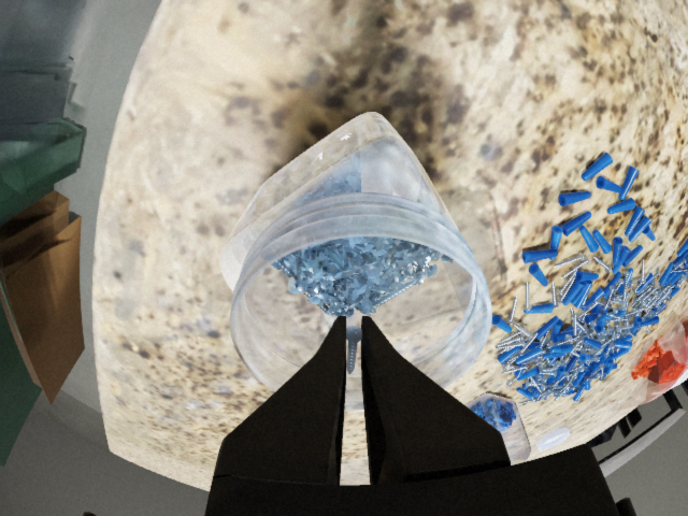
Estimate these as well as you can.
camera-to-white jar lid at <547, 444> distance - 451 mm
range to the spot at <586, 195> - 173 mm
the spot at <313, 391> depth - 64 mm
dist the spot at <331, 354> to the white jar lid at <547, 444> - 644 mm
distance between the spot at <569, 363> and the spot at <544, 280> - 158 mm
